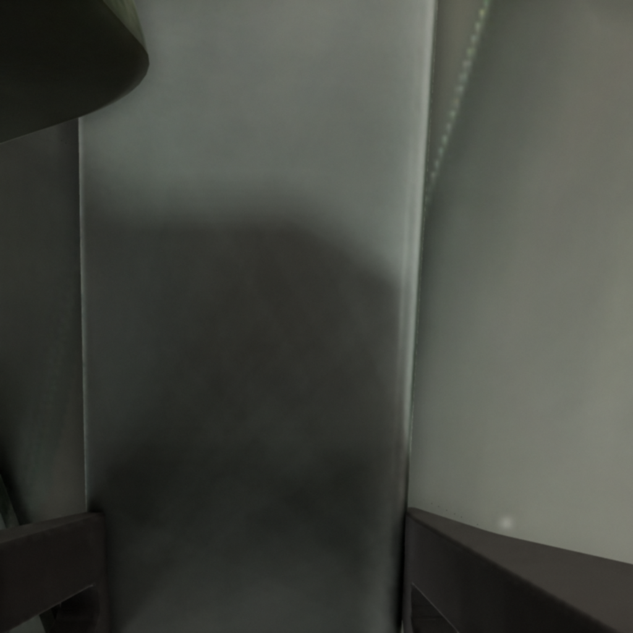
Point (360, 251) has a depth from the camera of 4 inches.
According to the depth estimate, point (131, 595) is 4 inches from the camera.
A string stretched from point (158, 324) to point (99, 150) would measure 1 inch.
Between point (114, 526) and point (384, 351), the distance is 2 inches.
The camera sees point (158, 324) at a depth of 4 inches.
